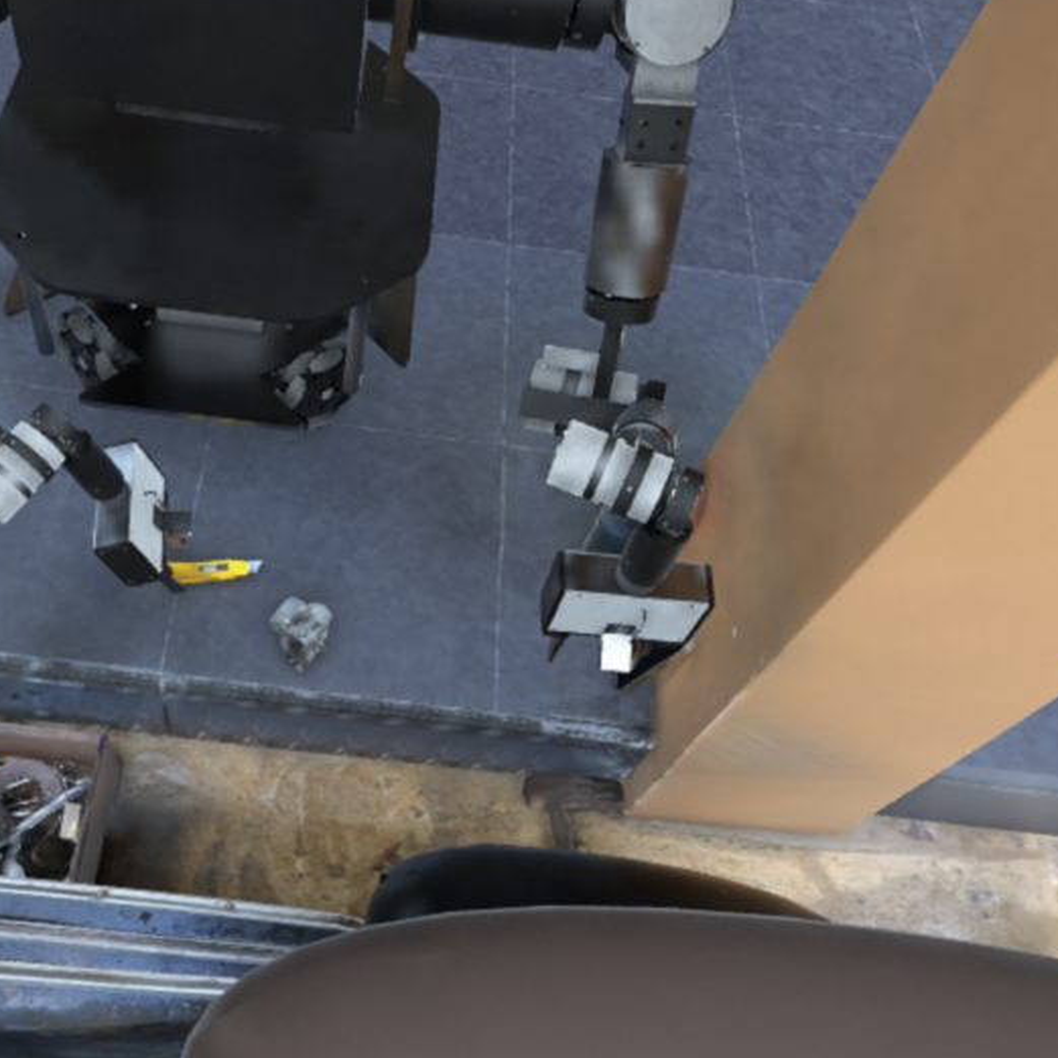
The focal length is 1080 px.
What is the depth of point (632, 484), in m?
0.844
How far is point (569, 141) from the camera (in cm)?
185.9
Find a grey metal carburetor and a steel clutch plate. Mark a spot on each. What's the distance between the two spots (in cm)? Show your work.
Grey metal carburetor: pixel (295, 634), depth ~ 127.0 cm
Steel clutch plate: pixel (27, 766), depth ~ 134.0 cm
Offset across the image ~ 37.9 cm
Depth offset = 134.0 - 127.0 = 7.0 cm
Total distance = sqrt(offset across the image**2 + depth offset**2) = sqrt(37.9**2 + 7.0**2) = 38.5 cm
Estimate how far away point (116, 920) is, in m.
1.062
